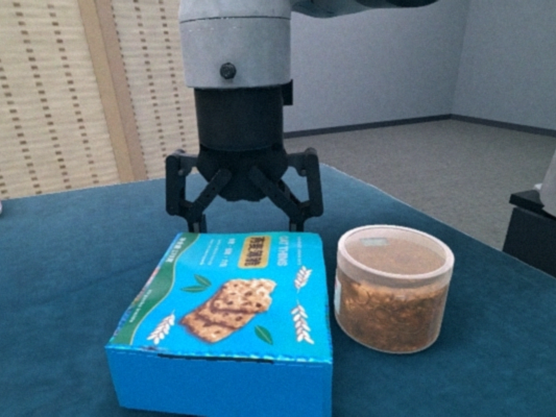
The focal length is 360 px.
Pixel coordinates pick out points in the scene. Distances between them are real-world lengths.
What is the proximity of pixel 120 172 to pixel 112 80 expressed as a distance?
0.710ft

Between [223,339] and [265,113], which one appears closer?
[223,339]

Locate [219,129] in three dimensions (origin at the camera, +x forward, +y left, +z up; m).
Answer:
(0.285, 0.046, 0.062)

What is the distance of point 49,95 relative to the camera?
763mm

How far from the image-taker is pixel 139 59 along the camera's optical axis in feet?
2.81

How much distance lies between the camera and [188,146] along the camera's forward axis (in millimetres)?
996

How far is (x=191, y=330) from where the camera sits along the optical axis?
0.23m

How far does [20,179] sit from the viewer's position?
774 millimetres

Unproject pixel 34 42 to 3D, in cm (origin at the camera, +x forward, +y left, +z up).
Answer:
(72.3, 50.1, 34.3)

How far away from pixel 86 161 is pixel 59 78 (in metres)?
0.19

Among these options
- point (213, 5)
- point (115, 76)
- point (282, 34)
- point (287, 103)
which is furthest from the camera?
point (115, 76)

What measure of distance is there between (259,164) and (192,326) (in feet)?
0.49

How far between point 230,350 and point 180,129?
849 mm

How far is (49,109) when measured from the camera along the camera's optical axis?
0.77m

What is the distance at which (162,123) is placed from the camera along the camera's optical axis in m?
0.93

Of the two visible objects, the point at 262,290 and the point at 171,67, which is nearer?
the point at 262,290

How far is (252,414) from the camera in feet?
0.71
